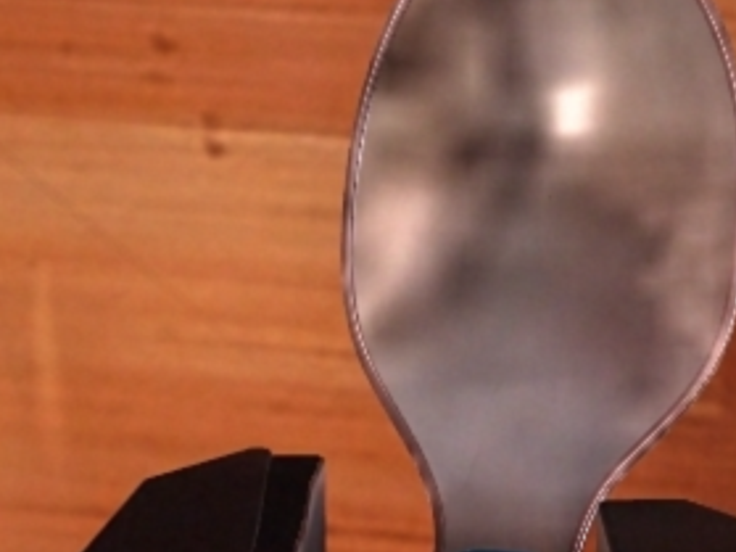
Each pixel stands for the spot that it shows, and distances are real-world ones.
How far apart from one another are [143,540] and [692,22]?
56 mm

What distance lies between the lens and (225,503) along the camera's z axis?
9.7 centimetres

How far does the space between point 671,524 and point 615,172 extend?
0.102 feet

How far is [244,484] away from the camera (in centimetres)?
10.0

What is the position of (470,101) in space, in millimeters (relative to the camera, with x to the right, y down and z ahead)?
(8, -14, 124)

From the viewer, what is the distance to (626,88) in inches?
4.73

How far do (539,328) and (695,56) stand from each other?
2.3cm

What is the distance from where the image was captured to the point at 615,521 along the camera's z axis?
102 mm

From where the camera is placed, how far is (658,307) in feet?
0.38

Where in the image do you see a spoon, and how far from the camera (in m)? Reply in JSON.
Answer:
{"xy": [608, 109], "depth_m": 0.121}

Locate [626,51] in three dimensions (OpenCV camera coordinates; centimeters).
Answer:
(2.0, -1.7, 12.0)

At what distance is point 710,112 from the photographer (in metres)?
0.12

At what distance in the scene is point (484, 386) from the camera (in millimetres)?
118

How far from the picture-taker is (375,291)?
122 mm
